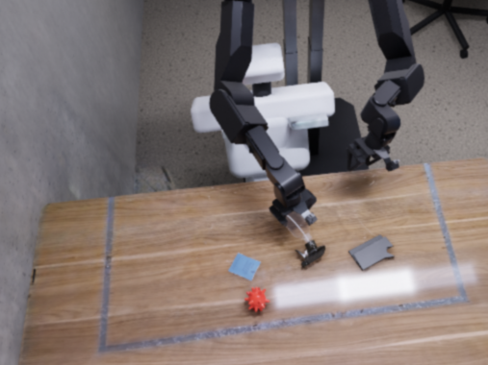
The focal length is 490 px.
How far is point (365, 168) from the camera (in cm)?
235.4
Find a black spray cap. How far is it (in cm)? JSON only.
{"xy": [311, 251], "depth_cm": 145.1}
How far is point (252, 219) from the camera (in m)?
1.54
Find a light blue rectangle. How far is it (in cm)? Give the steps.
Location: (249, 266)
Endpoints: (233, 261), (255, 271)
Apparent size = √((255 - 233)² + (271 - 261)²) = 24 px
True size ≈ 7.6 cm
Depth = focal length × true size / apparent size = 490 × 7.6 / 24 = 155.2 cm
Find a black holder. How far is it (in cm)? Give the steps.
Location: (369, 257)
Endpoints: (355, 261), (390, 244)
Apparent size = √((390 - 355)² + (261 - 244)²) = 39 px
True size ≈ 12.2 cm
Depth = focal length × true size / apparent size = 490 × 12.2 / 39 = 153.3 cm
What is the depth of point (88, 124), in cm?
207.0
